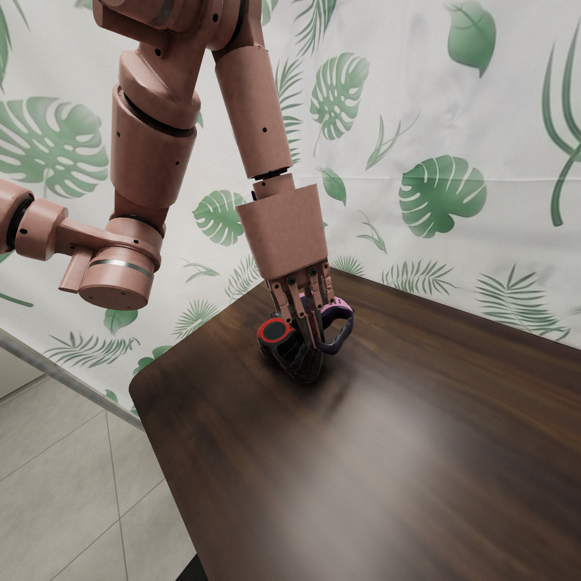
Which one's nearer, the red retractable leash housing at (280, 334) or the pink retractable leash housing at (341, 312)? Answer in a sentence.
The nearer to the camera, of the red retractable leash housing at (280, 334) and the pink retractable leash housing at (341, 312), is the pink retractable leash housing.

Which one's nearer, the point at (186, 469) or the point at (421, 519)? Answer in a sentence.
The nearer to the camera, of the point at (186, 469) and the point at (421, 519), is the point at (421, 519).

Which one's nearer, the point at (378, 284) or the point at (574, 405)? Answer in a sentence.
The nearer to the camera, of the point at (378, 284) and the point at (574, 405), is the point at (574, 405).

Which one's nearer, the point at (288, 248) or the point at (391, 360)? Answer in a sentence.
The nearer to the camera, of the point at (288, 248) and the point at (391, 360), is the point at (288, 248).

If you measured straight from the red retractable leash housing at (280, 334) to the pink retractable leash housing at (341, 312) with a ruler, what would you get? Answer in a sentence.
The vector from the red retractable leash housing at (280, 334) to the pink retractable leash housing at (341, 312) has a length of 5.9 in.

